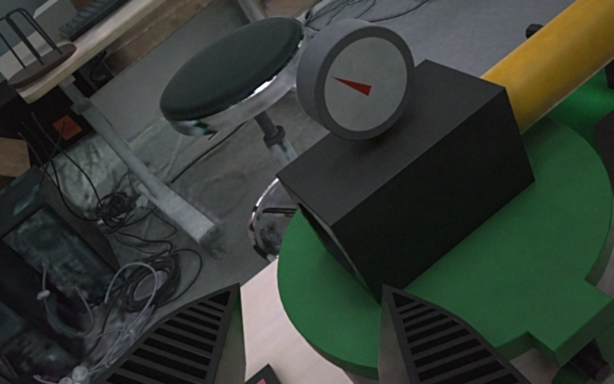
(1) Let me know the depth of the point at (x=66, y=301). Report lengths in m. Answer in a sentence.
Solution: The range from the camera to the point at (x=66, y=301) is 1.742 m.
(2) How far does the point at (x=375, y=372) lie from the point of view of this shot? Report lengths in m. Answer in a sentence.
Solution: The depth of the point at (x=375, y=372) is 0.166 m.
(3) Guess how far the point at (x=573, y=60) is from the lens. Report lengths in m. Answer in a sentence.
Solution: Along the camera's viewing axis, the point at (x=573, y=60) is 0.185 m out.
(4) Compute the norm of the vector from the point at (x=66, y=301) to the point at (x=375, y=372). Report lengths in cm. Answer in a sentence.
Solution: The distance from the point at (x=66, y=301) to the point at (x=375, y=372) is 176.0 cm.
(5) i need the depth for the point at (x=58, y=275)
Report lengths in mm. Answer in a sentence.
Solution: Seen from the camera, the point at (x=58, y=275) lies at a depth of 1611 mm.
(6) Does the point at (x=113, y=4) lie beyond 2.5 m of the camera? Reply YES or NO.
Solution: NO
